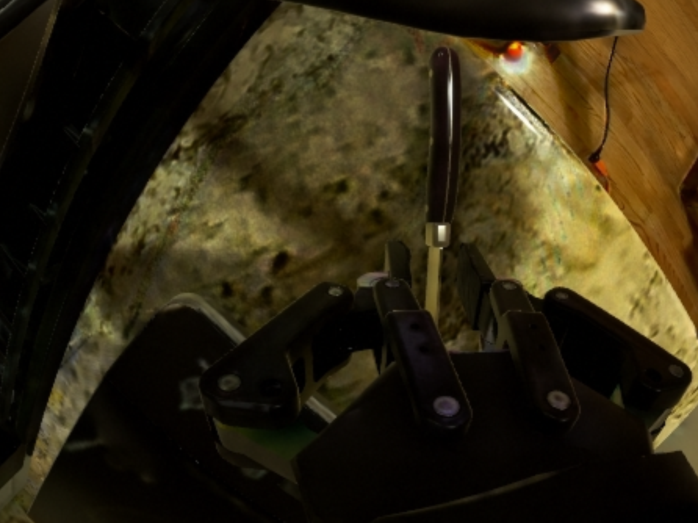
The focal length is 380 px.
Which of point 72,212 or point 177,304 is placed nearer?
point 177,304

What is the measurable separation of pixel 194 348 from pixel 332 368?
85 millimetres

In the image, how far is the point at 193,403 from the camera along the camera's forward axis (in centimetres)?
16.9

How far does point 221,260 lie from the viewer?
8.11 inches

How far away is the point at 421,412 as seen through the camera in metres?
0.069

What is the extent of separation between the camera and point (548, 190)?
7.18 inches

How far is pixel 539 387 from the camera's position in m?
0.073

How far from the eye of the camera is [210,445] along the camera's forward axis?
0.556 ft

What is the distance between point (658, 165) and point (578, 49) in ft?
1.625

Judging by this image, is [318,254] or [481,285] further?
[318,254]

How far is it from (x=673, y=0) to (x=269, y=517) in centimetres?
180.4

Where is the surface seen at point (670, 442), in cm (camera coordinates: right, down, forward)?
(130.2, 74.7, 104.6)

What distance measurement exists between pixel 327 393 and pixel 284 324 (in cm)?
13.6

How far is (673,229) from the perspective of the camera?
3.481 feet

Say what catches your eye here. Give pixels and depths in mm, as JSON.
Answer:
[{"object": "stove", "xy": [132, 71], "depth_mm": 159}, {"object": "paring knife", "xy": [437, 210], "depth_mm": 172}]

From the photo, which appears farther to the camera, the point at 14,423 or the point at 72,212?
the point at 14,423

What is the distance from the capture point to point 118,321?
8.79 inches

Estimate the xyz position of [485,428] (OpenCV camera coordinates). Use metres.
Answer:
(0.029, 0.035, 0.072)
